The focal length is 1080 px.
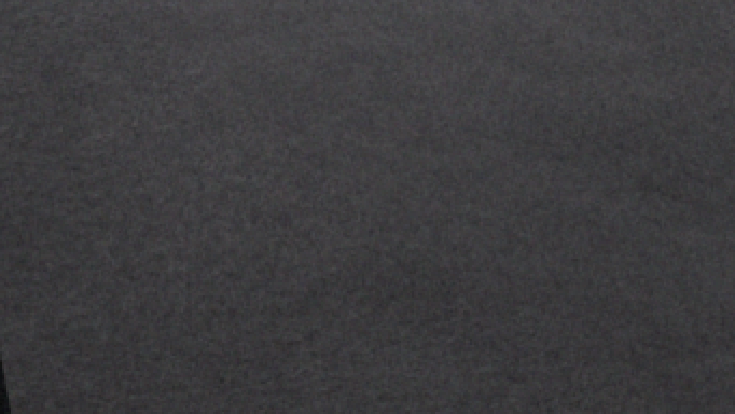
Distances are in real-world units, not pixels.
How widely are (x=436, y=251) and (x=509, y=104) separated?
78 millimetres

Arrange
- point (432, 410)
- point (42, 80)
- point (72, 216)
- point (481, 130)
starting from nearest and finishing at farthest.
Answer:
point (432, 410) → point (72, 216) → point (481, 130) → point (42, 80)

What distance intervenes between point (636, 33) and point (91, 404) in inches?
9.34

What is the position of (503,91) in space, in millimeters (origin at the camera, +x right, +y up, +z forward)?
(45, 38, 359)

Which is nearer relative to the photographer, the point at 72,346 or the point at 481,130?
the point at 72,346

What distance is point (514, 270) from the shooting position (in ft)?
0.948

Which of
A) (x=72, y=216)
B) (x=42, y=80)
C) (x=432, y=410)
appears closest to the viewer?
(x=432, y=410)

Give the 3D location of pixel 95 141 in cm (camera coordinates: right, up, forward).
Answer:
(-8.6, 2.1, 34.1)

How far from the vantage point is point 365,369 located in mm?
262

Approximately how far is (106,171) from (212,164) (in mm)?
32

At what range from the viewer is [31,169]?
33.0 cm

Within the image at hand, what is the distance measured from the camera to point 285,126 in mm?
346

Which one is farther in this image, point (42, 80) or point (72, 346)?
point (42, 80)

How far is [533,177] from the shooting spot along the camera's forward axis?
0.321m

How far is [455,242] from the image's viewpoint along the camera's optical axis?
0.299m

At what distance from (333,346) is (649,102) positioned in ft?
0.488

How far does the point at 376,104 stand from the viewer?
1.163 feet

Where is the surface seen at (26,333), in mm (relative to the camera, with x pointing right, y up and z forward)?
(-87, -32, 274)

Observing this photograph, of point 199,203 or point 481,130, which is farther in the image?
point 481,130

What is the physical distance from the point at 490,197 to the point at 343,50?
97 mm

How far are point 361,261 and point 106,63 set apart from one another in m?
0.140

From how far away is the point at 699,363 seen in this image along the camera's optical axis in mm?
261

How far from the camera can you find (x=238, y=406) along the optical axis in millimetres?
253
